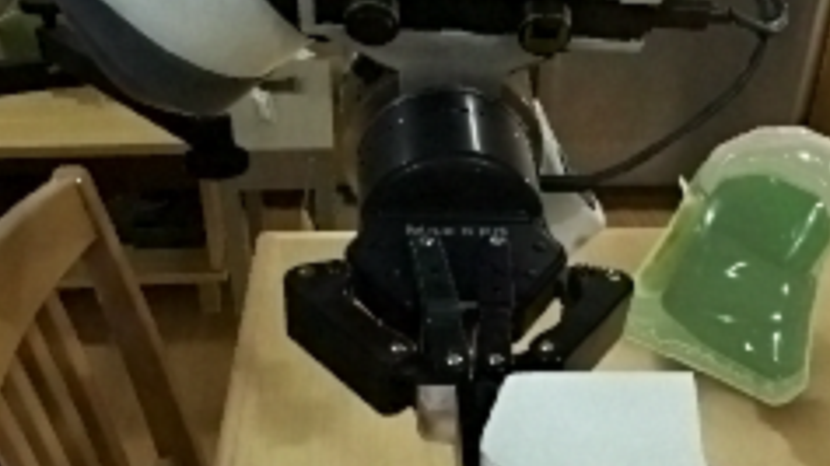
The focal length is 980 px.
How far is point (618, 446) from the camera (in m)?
0.291
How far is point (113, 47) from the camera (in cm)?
42.6
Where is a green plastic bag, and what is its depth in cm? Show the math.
Location: (758, 215)
Opposite edges: (701, 371), (812, 130)
Span in pixels = sqrt((812 - 701)^2 + (371 - 130)^2) = 265 px
Real span ≈ 22.2 cm
Depth = focal length * real span / span in pixels = 980 * 22.2 / 265 = 82.1 cm
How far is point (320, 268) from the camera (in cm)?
34.3
